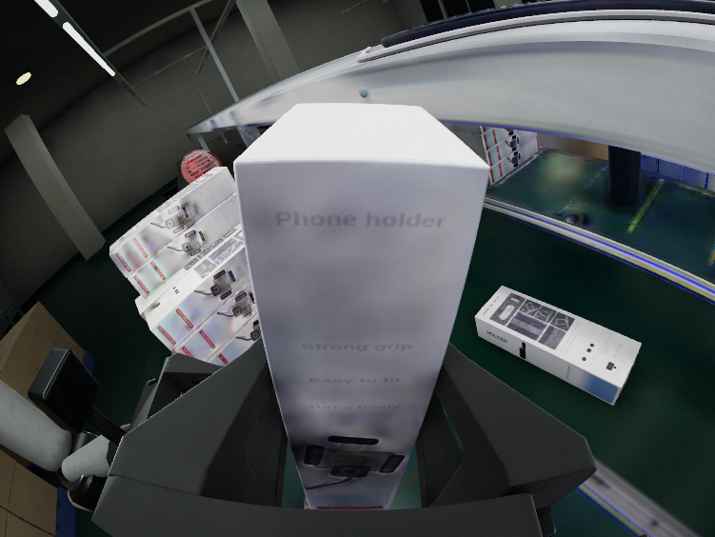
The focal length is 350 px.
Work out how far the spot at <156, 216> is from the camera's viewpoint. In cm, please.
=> approx. 41.5 cm
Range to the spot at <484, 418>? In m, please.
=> approx. 0.058 m
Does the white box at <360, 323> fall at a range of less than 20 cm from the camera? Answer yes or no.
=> yes
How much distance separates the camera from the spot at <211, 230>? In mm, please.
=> approx. 467 mm
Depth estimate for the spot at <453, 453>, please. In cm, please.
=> approx. 9.2 cm
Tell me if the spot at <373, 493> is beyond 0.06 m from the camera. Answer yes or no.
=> yes
